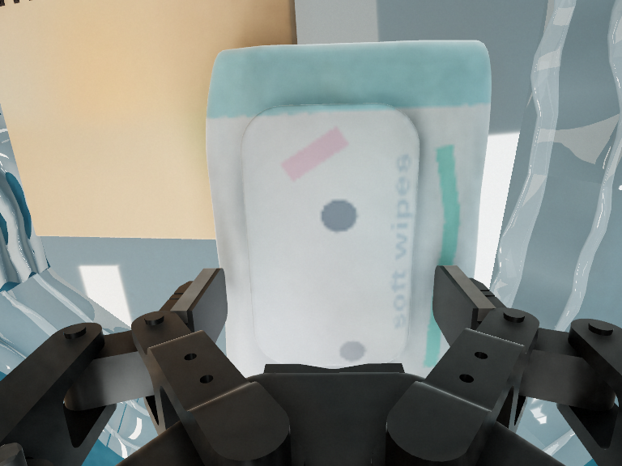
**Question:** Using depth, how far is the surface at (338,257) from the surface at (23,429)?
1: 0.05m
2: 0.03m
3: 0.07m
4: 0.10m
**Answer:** 4

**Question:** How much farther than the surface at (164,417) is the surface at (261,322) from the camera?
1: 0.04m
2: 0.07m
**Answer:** 2

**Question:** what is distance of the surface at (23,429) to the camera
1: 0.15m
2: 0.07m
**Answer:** 2

